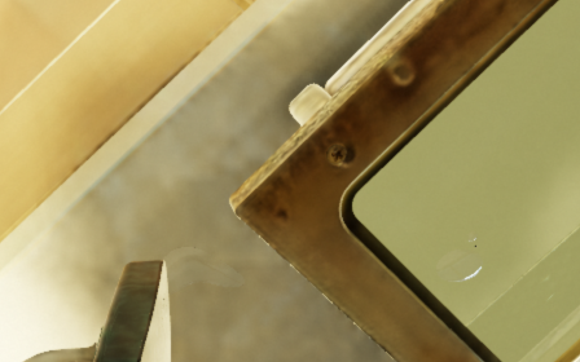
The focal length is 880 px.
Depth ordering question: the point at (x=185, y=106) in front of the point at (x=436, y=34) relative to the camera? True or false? False
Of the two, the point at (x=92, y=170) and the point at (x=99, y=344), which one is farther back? The point at (x=92, y=170)
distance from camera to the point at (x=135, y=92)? Around 16.7 inches
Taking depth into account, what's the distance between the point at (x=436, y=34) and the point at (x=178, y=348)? Around 7.7 inches
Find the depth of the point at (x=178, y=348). Around 16.4 inches
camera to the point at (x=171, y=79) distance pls Around 16.0 inches
